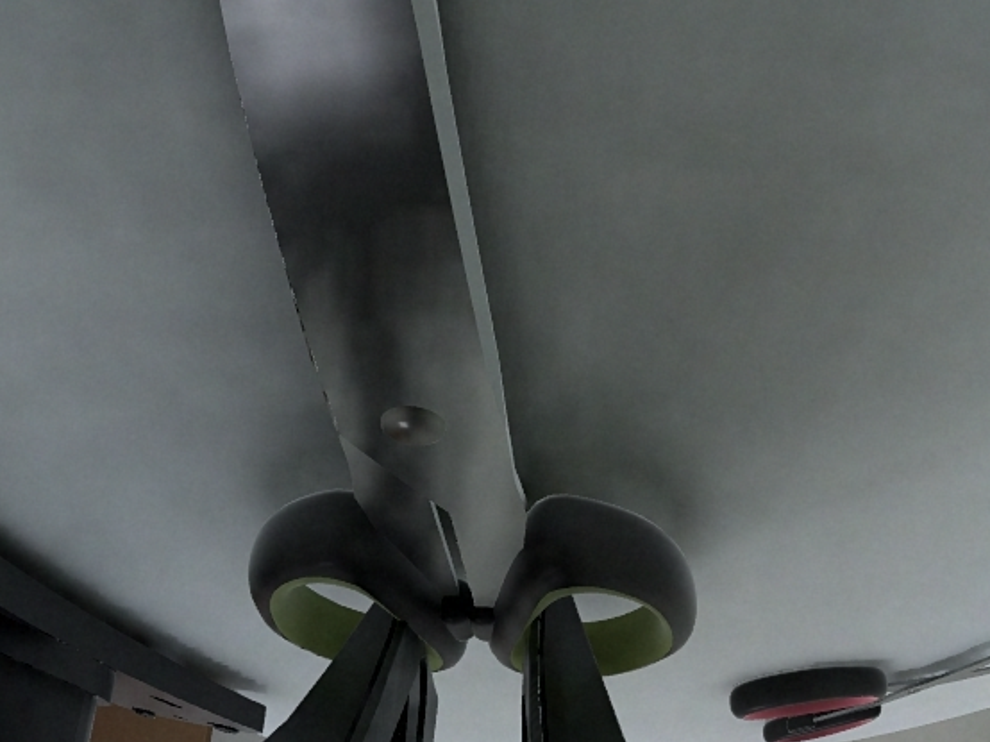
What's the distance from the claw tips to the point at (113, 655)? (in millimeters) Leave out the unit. 116
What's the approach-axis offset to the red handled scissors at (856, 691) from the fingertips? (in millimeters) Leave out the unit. 29
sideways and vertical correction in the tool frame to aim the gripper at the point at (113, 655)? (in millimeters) left 99, down 60
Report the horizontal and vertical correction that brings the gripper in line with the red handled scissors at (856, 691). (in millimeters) right 103, down 95
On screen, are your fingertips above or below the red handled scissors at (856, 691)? above
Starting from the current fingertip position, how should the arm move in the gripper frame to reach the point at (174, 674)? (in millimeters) left 94, down 85, forward 26
